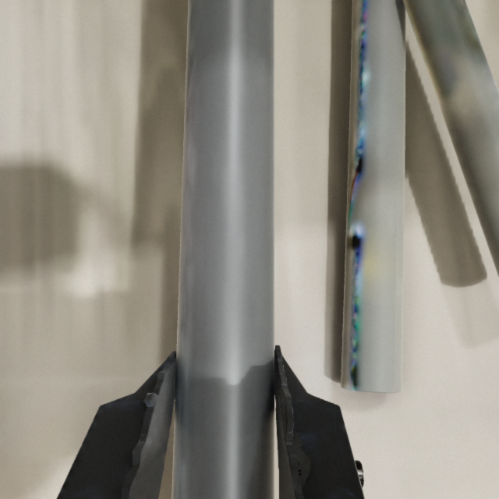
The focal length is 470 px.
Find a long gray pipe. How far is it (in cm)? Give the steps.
Position in the image: (243, 249)
Opposite edges: (180, 249), (274, 249)
Size in pixels = 274 - 180 = 94 px
Real size ≈ 2.6 cm
Depth = focal length * real size / size in pixels = 470 * 2.6 / 94 = 13.0 cm
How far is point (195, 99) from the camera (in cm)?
13.2
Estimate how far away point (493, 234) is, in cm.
18.1
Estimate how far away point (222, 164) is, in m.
0.125
